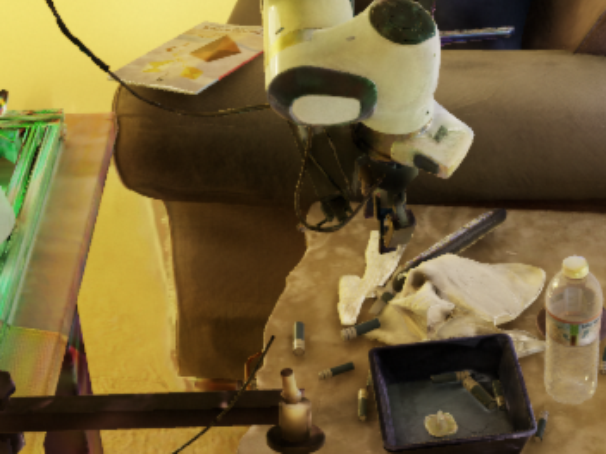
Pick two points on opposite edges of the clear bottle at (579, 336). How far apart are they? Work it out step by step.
True size ≈ 6.0 cm
Opposite edges: (546, 336), (598, 337)
Size in pixels = √((598 − 546)² + (337 − 336)²) = 52 px
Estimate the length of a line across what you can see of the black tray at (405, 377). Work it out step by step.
True size ≈ 17.3 cm
Opposite edges: (375, 408), (526, 391)
Size in pixels = √((526 − 375)² + (408 − 391)²) = 152 px
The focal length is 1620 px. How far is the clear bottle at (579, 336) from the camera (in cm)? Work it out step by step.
Depth = focal length × true size ÷ size in pixels = 1620 × 6.0 ÷ 52 = 186.9 cm
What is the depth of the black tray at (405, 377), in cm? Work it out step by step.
Depth = focal length × true size ÷ size in pixels = 1620 × 17.3 ÷ 152 = 184.4 cm
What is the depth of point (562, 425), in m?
1.868
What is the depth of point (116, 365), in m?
2.818
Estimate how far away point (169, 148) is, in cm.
223.1
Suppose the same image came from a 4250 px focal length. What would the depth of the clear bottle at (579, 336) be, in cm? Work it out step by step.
Depth = focal length × true size ÷ size in pixels = 4250 × 6.0 ÷ 52 = 490.4 cm
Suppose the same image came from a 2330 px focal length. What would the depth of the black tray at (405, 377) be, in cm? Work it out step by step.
Depth = focal length × true size ÷ size in pixels = 2330 × 17.3 ÷ 152 = 265.2 cm
